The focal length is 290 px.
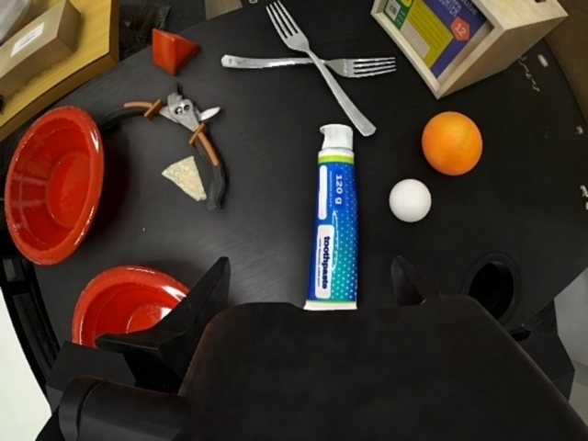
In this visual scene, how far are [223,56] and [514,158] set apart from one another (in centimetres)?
36.2

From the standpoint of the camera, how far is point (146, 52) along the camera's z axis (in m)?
0.295

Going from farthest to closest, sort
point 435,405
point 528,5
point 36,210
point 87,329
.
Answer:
point 36,210, point 87,329, point 528,5, point 435,405

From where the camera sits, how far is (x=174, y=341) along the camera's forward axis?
8.7 cm

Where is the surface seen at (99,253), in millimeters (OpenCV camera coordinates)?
(-218, 37, 278)

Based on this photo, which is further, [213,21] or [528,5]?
[213,21]

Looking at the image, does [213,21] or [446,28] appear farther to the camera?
[213,21]

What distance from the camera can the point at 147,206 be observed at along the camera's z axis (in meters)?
0.281

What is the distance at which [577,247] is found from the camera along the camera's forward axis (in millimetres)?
272

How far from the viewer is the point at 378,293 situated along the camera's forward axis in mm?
273

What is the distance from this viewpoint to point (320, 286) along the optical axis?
25.6cm

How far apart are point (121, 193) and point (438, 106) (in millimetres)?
366

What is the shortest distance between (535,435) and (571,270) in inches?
17.59

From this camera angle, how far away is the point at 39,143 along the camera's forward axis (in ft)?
0.826

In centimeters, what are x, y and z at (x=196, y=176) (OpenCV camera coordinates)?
(-9.9, -4.4, 28.2)

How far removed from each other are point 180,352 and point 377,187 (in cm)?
23.8

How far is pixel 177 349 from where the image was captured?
0.089 meters
